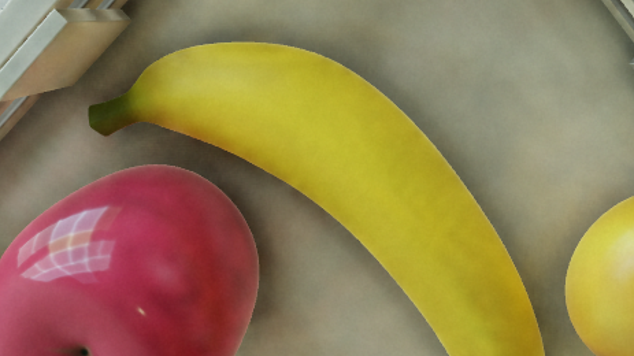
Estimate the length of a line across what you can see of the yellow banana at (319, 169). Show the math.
Real size ≈ 14.3 cm
Edges: (162, 57), (537, 324)
Size in the image = sqrt((537 - 162)^2 + (324 - 57)^2) = 460 px
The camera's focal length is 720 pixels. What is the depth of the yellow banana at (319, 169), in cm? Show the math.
Depth = focal length * real size / size in the image = 720 * 14.3 / 460 = 22.4 cm
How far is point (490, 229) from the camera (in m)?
0.228
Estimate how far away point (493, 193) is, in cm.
25.0
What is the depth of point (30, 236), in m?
0.202
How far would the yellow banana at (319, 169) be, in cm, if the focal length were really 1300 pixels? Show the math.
Depth = focal length * real size / size in the image = 1300 * 14.3 / 460 = 40.4 cm
